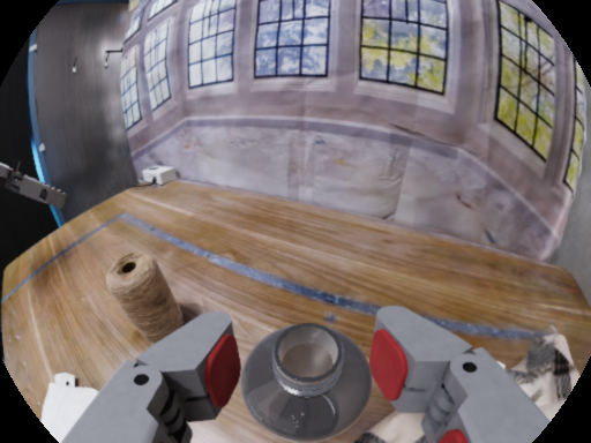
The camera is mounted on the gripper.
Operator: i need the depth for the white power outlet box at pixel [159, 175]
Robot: 66.8 cm from the camera.
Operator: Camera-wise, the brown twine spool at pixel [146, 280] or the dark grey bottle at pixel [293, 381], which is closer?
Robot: The dark grey bottle is closer.
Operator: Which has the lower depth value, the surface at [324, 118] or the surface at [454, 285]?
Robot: The surface at [454, 285] sits closer.
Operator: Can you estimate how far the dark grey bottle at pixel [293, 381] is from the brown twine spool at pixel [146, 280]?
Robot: They're about 19.4 cm apart.
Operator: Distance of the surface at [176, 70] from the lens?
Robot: Depth: 50.3 cm.
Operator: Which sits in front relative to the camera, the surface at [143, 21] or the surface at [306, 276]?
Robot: The nearer one is the surface at [306, 276].
